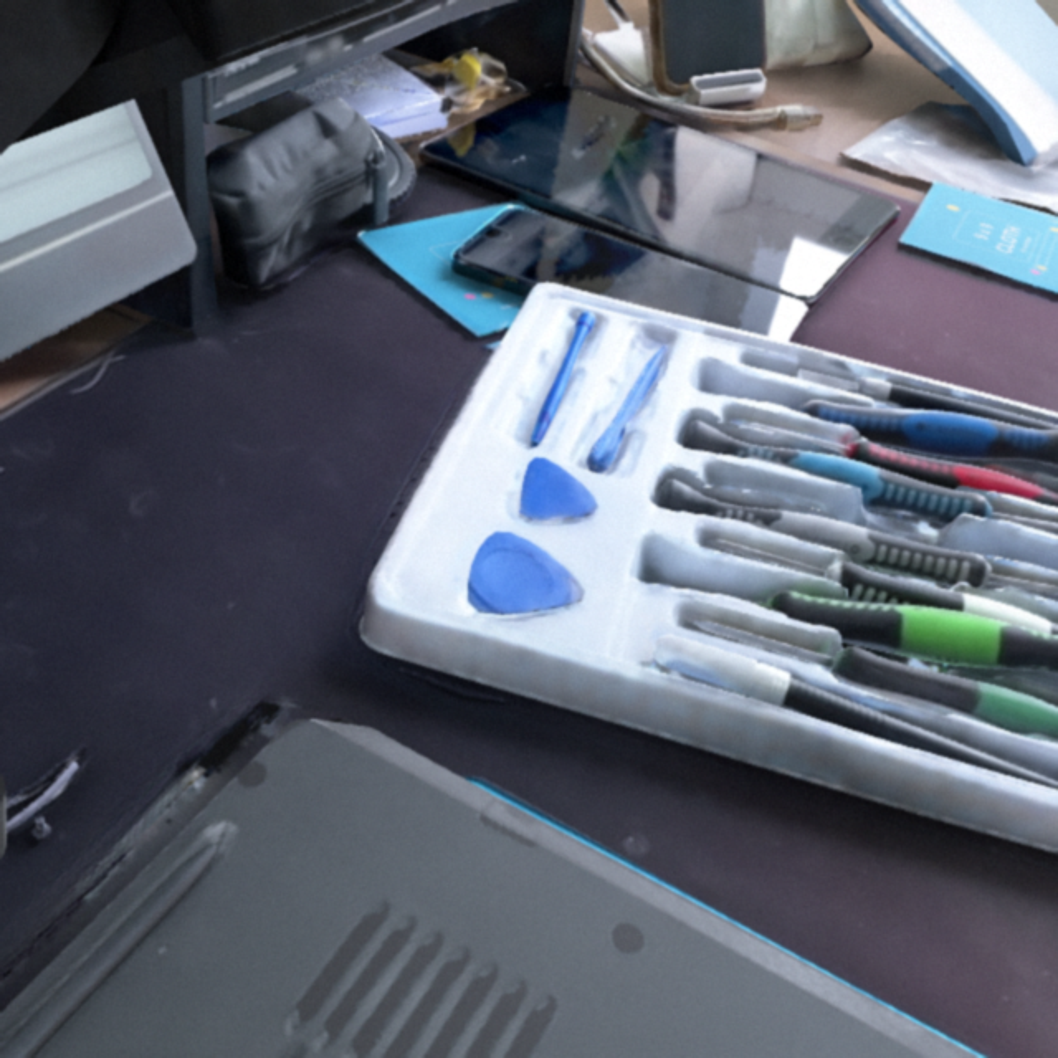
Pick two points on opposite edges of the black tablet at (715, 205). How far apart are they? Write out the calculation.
Physical span ~ 20.5 cm
Opposite edges: (472, 119), (859, 257)
Apparent span = sqrt((859 - 472)**2 + (257 - 119)**2) = 411 px
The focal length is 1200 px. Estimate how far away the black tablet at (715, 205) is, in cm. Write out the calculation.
Depth = focal length * physical span / apparent span = 1200 * 20.5 / 411 = 59.9 cm
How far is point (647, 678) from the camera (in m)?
0.308
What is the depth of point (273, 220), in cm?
44.1
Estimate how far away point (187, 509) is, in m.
0.363
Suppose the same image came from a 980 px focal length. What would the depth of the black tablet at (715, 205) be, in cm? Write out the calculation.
Depth = focal length * physical span / apparent span = 980 * 20.5 / 411 = 48.9 cm
